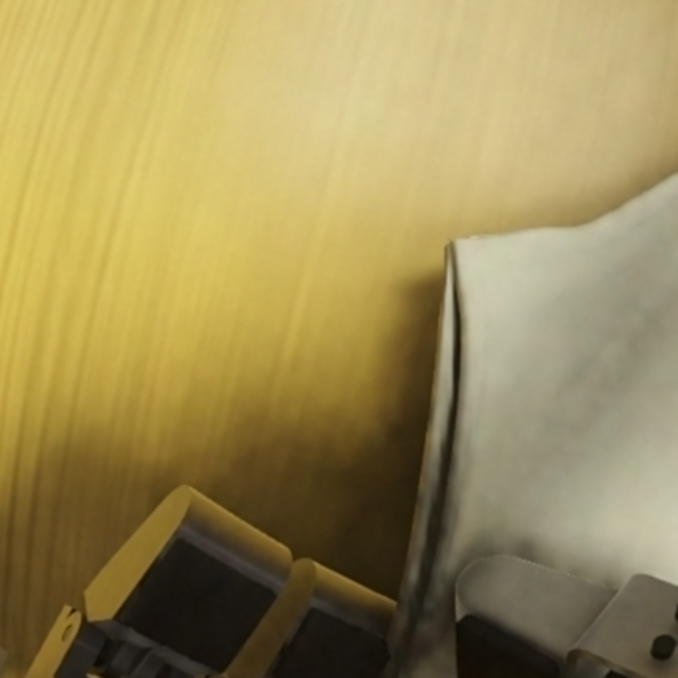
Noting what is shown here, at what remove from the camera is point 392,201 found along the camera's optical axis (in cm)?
12.6

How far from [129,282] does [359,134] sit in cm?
6.0

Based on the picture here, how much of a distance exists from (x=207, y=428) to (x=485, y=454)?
6.4 centimetres

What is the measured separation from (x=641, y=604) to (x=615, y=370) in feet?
0.17

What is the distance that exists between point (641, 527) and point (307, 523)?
0.08m

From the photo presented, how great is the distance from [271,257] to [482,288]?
0.173 feet

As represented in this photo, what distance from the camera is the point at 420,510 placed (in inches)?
3.88

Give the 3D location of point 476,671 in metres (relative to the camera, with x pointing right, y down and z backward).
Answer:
(0.024, 0.063, -0.104)

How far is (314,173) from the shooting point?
0.411 ft

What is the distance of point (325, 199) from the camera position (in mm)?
126

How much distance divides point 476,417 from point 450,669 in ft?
0.25

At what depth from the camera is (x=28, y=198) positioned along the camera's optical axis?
0.419 ft

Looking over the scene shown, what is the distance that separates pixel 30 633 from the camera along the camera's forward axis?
0.15 m

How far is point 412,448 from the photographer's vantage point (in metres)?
0.14

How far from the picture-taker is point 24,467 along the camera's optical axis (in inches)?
5.57

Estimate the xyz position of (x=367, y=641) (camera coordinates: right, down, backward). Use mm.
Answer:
(5, 58, -109)

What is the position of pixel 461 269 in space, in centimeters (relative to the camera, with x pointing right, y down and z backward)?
(1.8, -1.0, -9.1)

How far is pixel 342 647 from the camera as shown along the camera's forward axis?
10.6 cm
